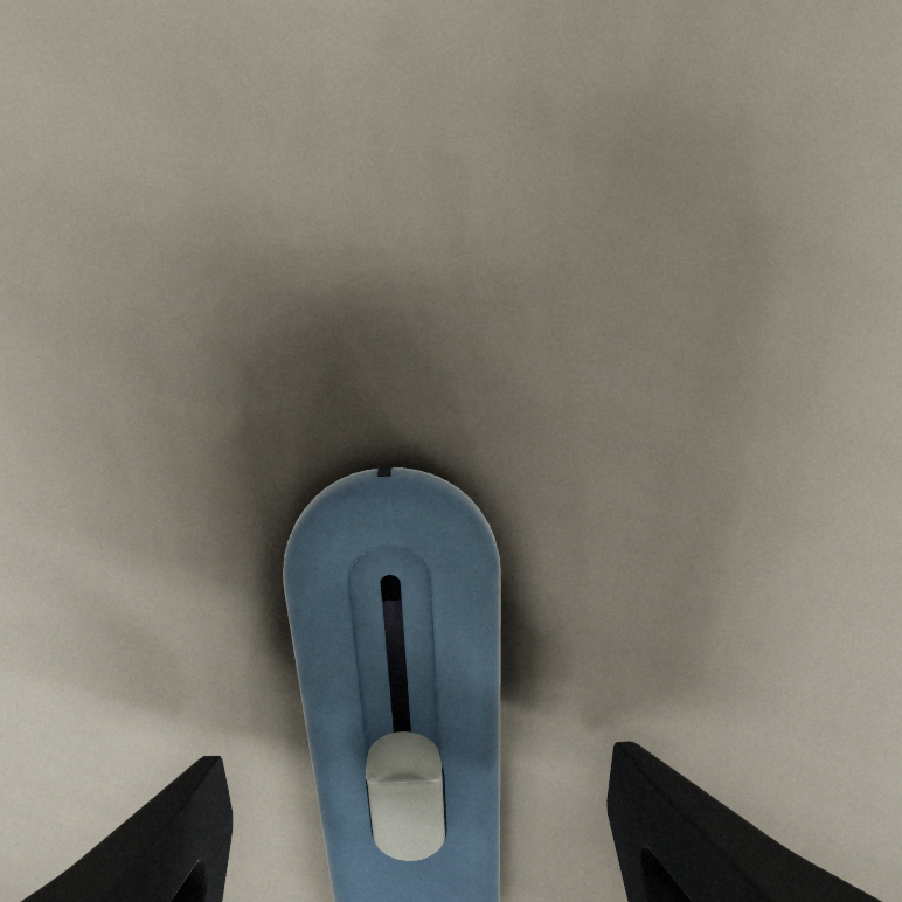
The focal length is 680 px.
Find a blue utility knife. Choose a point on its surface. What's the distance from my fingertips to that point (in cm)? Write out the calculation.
Where the fingertips would meet: at (418, 779), depth ≈ 10.6 cm
Blue utility knife: at (413, 635), depth ≈ 9.5 cm
Forward = object depth − fingertip depth = 9.5 − 10.6 = -1.1 cm
Right of the fingertips ≈ -0.1 cm
Down from the fingertips ≈ -2.4 cm
Distance = √(forward² + right² + down²) = √((-1.1)² + (-0.1)² + (-2.4)²) = 2.6 cm
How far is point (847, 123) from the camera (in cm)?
7.9
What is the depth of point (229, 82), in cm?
7.9
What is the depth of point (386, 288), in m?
0.09
